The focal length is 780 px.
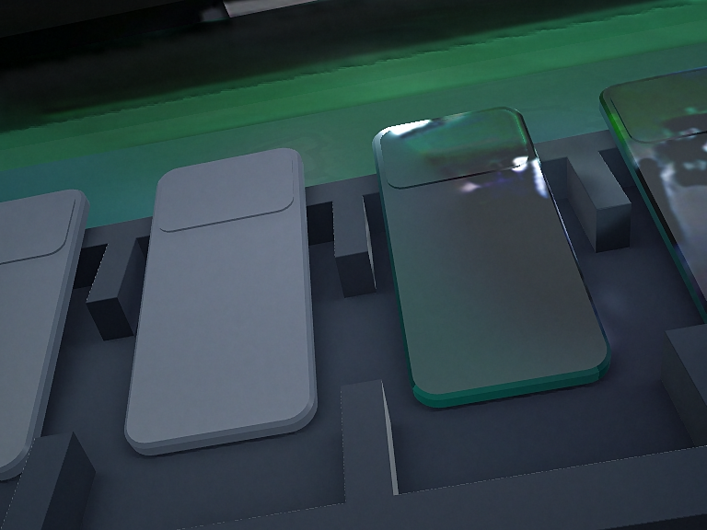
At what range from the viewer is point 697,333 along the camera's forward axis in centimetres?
26.7

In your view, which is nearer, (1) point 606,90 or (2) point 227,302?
(2) point 227,302

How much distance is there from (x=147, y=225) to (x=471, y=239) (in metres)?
0.168

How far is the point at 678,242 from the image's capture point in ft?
1.042

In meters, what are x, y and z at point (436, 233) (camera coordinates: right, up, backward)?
(0.037, 0.014, -0.345)

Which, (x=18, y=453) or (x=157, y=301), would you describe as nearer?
(x=18, y=453)

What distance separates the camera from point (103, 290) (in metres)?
0.359

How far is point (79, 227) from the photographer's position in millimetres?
394

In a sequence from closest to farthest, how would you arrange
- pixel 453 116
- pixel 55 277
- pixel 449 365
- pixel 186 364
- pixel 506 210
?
pixel 449 365 < pixel 186 364 < pixel 506 210 < pixel 55 277 < pixel 453 116

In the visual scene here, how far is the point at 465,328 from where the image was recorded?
308 millimetres

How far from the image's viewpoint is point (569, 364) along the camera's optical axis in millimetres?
289

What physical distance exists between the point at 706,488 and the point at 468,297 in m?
0.122

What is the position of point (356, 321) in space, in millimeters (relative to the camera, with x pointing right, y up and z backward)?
(1, -25, -344)

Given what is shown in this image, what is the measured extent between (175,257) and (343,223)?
8.0 centimetres

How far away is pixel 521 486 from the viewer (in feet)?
0.761

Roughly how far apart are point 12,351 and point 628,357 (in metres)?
0.259

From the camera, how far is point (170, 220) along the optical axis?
14.98 inches

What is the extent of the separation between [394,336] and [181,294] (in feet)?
0.318

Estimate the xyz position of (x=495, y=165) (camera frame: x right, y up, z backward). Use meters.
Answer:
(0.067, 0.047, -0.366)

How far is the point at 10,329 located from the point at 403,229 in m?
0.183

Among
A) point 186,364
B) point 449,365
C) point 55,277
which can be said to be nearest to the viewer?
point 449,365

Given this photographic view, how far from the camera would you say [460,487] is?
0.774 ft

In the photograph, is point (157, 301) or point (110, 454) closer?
point (110, 454)
